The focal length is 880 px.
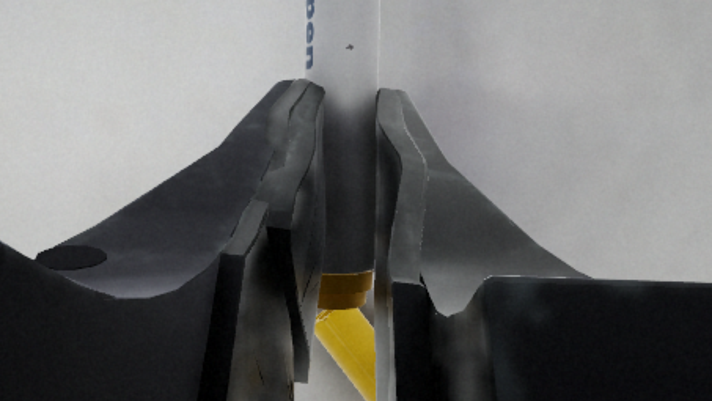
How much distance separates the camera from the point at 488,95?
0.211 meters

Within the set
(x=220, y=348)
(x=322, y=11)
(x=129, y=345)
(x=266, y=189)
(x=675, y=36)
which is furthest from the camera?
(x=675, y=36)

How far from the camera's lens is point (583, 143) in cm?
21.2

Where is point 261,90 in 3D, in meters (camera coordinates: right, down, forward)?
(-0.022, -0.026, 0.213)

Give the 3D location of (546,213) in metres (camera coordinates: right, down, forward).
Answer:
(0.046, 0.003, 0.214)

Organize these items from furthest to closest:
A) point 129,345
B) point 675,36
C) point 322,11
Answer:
point 675,36 → point 322,11 → point 129,345

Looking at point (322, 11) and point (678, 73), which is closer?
point (322, 11)

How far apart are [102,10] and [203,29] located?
0.024m

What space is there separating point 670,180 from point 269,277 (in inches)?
5.80

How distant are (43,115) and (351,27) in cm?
10.9

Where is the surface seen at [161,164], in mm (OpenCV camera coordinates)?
(-47, -9, 216)

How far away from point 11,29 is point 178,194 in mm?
140

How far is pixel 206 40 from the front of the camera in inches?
8.34

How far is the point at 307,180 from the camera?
0.342ft

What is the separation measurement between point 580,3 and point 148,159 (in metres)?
0.110

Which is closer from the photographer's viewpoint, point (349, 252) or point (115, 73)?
point (349, 252)

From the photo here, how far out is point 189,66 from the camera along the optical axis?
0.213 meters

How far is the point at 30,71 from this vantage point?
214 millimetres

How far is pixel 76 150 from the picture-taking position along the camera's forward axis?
216 millimetres

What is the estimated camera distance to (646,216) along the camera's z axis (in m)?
0.213

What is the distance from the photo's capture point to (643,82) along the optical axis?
0.210m

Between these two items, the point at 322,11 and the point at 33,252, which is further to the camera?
the point at 33,252
